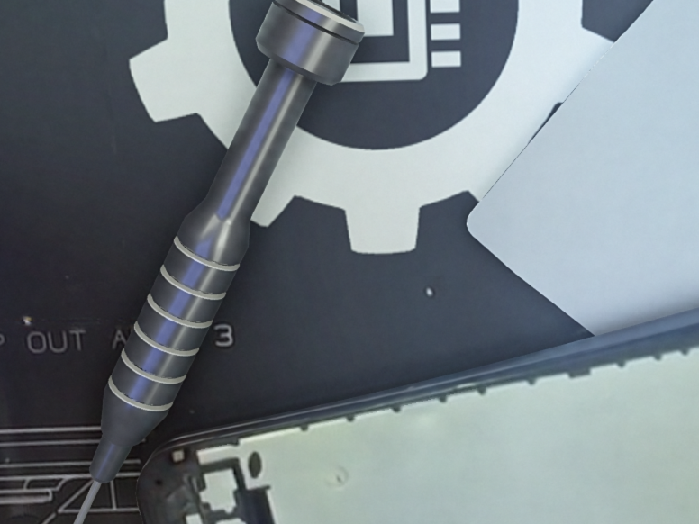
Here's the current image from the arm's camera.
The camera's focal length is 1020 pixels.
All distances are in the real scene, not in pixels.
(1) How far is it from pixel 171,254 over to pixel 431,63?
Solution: 6cm.
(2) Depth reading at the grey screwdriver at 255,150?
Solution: 17cm.
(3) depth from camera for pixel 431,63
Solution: 18cm.
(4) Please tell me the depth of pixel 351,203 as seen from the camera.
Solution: 19cm.
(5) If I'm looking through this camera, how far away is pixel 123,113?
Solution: 19cm.
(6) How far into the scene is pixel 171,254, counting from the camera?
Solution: 18cm.
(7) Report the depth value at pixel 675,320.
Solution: 18cm.
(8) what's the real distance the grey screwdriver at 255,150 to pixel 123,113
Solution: 3cm.
